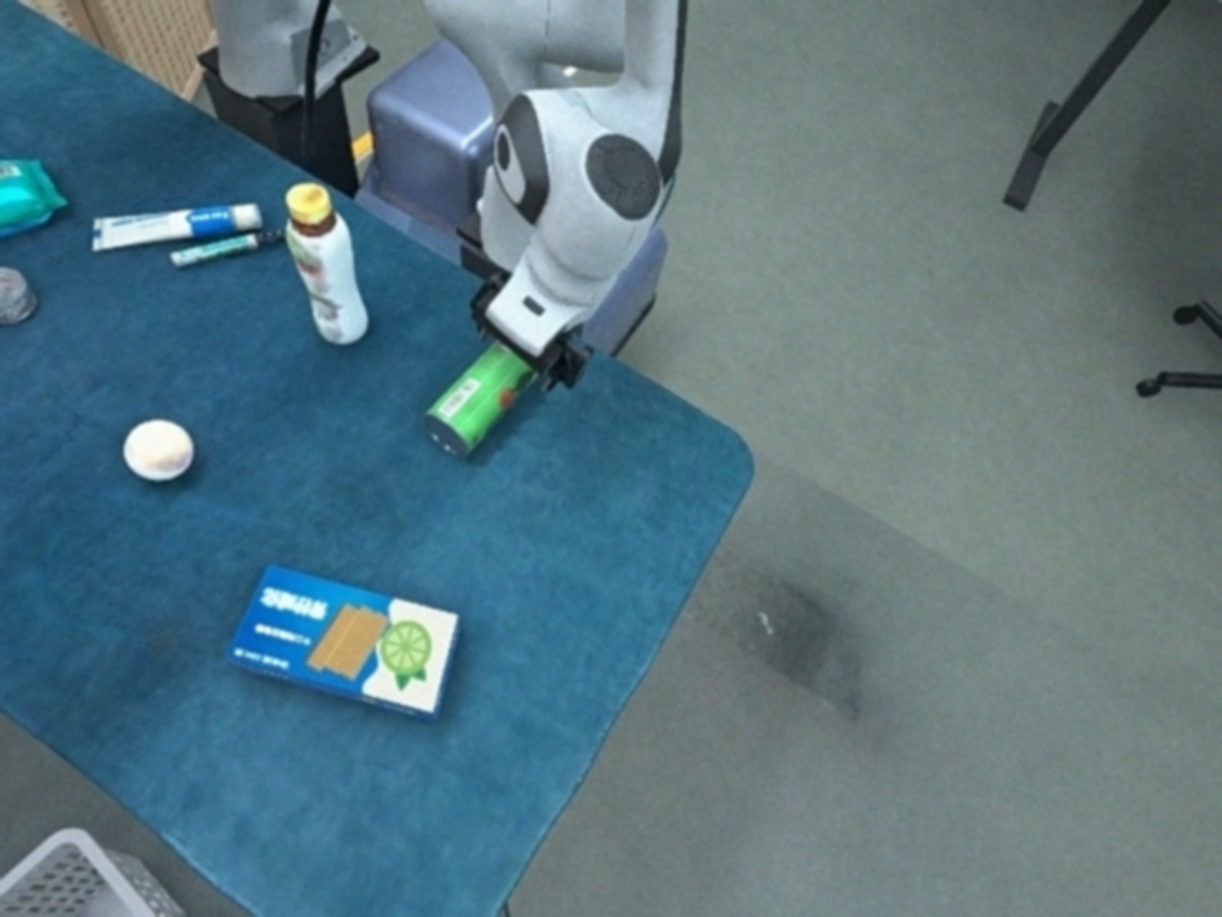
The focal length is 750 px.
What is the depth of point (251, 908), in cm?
65.7
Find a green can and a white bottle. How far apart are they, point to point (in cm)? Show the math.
Green can: pixel (445, 417), depth ~ 83.8 cm
White bottle: pixel (327, 258), depth ~ 81.0 cm
Difference in the image plane ~ 20.8 cm
Depth difference = 83.8 - 81.0 = 2.8 cm
Total distance = sqrt(difference in the image plane**2 + depth difference**2) = sqrt(20.8**2 + 2.8**2) = 21.0 cm
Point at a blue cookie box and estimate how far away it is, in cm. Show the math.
Pixel: (375, 663)
Edges: (246, 614), (448, 668)
Span in the image = sqrt((448 - 246)**2 + (668 - 614)**2) = 209 px
True span ~ 20.0 cm
Distance from the camera = focal length * true span / span in the image = 750 * 20.0 / 209 = 71.8 cm
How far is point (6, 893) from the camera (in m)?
1.022
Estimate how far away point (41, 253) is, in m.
0.938
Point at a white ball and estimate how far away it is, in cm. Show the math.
Pixel: (163, 446)
Edges: (158, 420), (158, 479)
Span in the image = 479 - 420 = 59 px
True span ~ 6.2 cm
Distance from the camera = focal length * true span / span in the image = 750 * 6.2 / 59 = 78.8 cm
